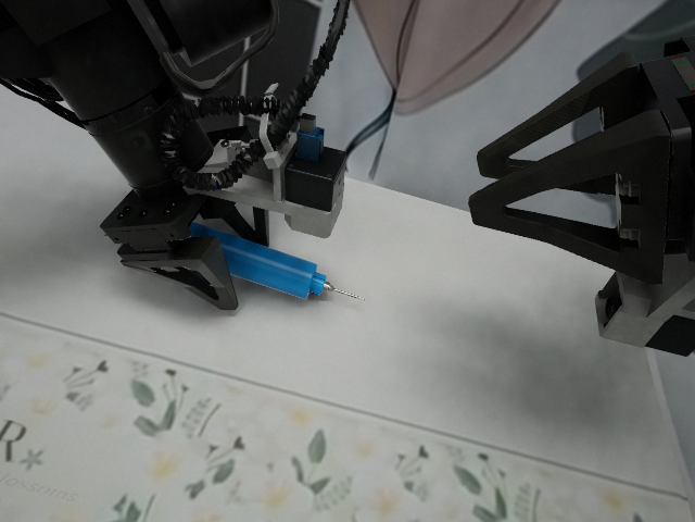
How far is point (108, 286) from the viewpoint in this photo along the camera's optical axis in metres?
0.341

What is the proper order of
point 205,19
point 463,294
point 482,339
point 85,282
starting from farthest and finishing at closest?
point 463,294
point 482,339
point 85,282
point 205,19

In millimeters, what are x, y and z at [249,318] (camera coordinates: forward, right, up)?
(347, -74, -43)

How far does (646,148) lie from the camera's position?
0.516 feet

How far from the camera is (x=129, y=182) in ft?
0.915

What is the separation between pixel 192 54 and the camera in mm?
252

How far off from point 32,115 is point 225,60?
0.197 m

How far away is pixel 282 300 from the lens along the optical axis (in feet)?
1.189

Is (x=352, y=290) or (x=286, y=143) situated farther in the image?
(x=352, y=290)

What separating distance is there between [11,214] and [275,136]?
260 millimetres

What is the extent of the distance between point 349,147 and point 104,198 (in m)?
0.230

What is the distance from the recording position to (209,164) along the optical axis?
279mm

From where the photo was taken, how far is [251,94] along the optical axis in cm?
41.9

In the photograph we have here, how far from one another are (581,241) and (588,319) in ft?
0.820

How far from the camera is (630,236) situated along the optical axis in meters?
0.184

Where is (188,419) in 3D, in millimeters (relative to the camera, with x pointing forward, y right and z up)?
(295, -102, -101)

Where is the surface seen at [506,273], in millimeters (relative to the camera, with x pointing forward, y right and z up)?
(426, 147, -12)

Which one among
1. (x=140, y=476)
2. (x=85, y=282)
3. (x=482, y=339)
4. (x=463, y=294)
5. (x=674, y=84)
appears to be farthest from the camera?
(x=463, y=294)

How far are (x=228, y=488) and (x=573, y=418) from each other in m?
0.254

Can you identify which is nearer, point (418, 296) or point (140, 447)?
point (140, 447)

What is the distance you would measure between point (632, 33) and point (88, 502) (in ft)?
1.512

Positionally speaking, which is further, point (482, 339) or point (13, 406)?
point (482, 339)

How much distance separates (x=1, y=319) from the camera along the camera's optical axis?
31.1cm
